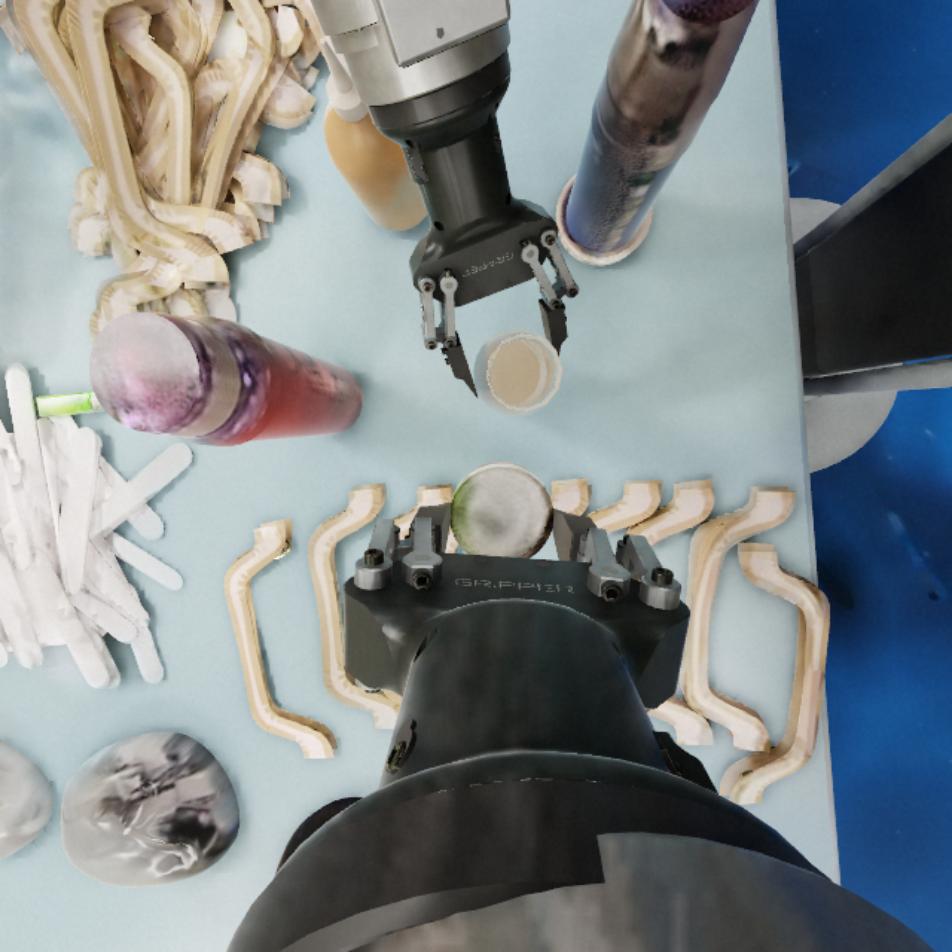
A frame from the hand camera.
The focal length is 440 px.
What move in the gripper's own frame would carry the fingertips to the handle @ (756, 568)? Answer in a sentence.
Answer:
My fingers reach the handle @ (756, 568) once I move 25.5 cm right, 11.7 cm down and 18.5 cm forward.
